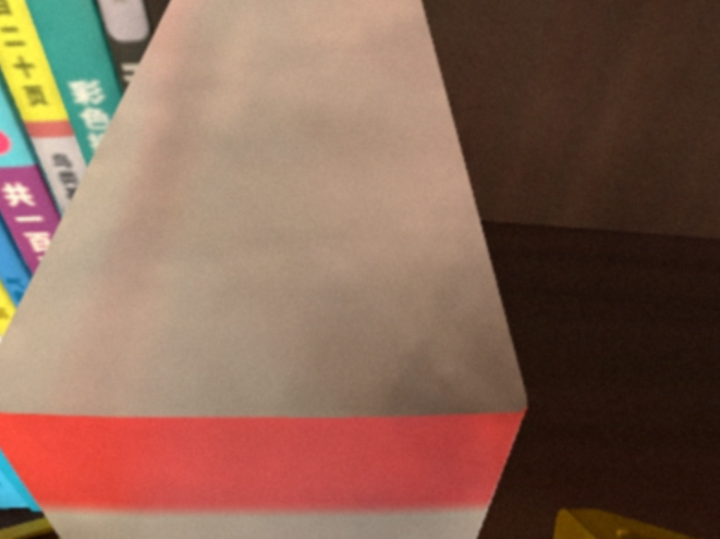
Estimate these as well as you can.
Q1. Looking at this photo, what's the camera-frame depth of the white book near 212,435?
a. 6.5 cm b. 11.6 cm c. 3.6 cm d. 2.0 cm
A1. c

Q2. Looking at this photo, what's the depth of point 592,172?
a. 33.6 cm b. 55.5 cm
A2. a

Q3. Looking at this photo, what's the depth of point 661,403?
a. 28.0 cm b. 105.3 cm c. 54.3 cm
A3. a

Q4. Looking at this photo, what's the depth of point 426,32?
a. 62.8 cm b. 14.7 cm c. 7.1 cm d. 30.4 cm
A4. c

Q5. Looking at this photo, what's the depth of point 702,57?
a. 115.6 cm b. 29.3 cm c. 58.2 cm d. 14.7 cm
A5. b

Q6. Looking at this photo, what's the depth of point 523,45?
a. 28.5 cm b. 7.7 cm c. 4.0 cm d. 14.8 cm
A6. a

